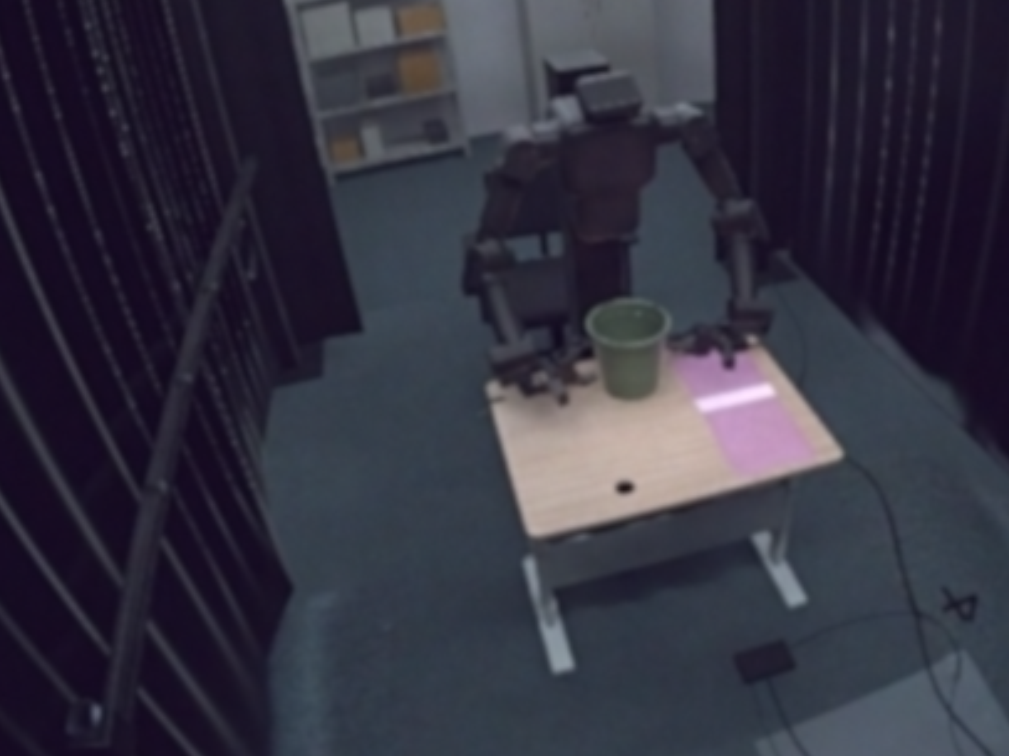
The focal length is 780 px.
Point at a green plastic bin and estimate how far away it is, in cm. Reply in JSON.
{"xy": [630, 348], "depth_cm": 192.7}
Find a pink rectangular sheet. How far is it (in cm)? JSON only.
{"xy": [749, 397], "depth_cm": 200.4}
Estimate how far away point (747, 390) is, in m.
2.030
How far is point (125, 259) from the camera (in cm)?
159.0
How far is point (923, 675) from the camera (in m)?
1.910
